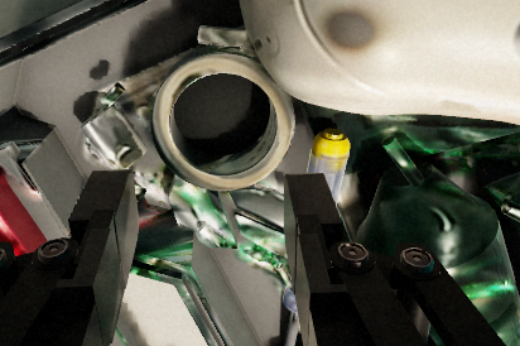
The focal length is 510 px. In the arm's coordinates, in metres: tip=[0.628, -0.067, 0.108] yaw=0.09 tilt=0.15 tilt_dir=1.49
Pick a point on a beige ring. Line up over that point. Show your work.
Beige ring: pixel (226, 174)
Where the gripper would land: (209, 99)
Error right in the picture ≈ 0.006 m
Error up in the picture ≈ -0.023 m
Picture right, in the arm's axes = (cos(yaw), sin(yaw)) = (cos(0.09), sin(0.09)) = (0.996, 0.090)
Picture up, in the arm's axes = (-sin(yaw), cos(yaw)) = (-0.090, 0.996)
Move = error right × picture right + error up × picture up = 0.006 × (0.996, 0.090) + (-0.023) × (-0.090, 0.996) = (0.008, -0.022) m
New position = tip + move = (0.628, -0.067) + (0.008, -0.022) = (0.636, -0.089) m
Distance to move = √(0.008² + (-0.022)²) = 0.023 m
Lined up already (within 0.02 m)? 0.023 ≥ 0.02, so no
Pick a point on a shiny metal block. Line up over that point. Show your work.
Shiny metal block: pixel (107, 139)
Where the gripper would land: (209, 99)
Error right in the picture ≈ -0.038 m
Error up in the picture ≈ -0.015 m
Picture right, in the arm's axes = (cos(yaw), sin(yaw)) = (cos(0.09), sin(0.09)) = (0.996, 0.090)
Picture up, in the arm's axes = (-sin(yaw), cos(yaw)) = (-0.090, 0.996)
Move = error right × picture right + error up × picture up = -0.038 × (0.996, 0.090) + (-0.015) × (-0.090, 0.996) = (-0.036, -0.018) m
New position = tip + move = (0.628, -0.067) + (-0.036, -0.018) = (0.592, -0.085) m
Distance to move = √((-0.036)² + (-0.018)²) = 0.040 m
Lined up already (within 0.02 m)? 0.040 ≥ 0.02, so no
